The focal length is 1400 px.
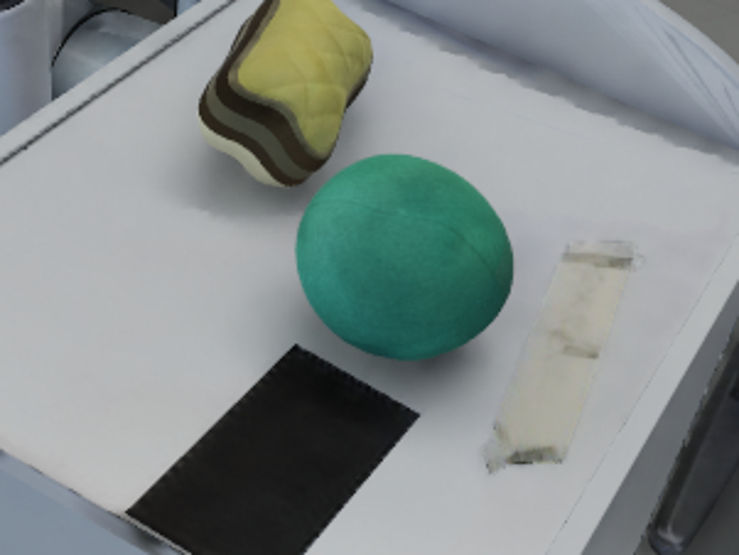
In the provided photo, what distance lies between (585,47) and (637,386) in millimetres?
184

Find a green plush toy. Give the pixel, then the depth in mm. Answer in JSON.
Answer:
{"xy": [403, 291], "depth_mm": 425}

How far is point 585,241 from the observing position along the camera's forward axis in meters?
0.52

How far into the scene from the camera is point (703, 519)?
1.49 metres

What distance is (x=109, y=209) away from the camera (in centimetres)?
49.9

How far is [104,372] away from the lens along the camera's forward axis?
441mm

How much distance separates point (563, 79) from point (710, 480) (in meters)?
1.01

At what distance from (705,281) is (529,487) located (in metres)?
0.13

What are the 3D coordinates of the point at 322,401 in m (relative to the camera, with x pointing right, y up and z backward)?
(-0.015, -0.039, -0.444)

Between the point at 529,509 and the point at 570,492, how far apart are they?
0.02 m

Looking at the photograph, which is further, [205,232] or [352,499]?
[205,232]

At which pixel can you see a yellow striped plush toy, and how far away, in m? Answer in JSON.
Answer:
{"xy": [286, 50], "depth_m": 0.499}

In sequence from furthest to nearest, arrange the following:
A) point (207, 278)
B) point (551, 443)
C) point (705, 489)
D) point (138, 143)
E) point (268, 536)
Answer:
point (705, 489) > point (138, 143) > point (207, 278) > point (551, 443) > point (268, 536)

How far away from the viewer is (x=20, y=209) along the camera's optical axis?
0.49 m

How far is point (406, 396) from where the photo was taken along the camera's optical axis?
451mm

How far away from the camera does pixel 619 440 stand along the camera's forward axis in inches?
17.65

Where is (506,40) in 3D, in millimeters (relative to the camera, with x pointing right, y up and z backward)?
(60, 103, -613)

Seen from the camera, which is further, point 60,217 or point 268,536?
point 60,217

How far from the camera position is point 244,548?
39.8 centimetres
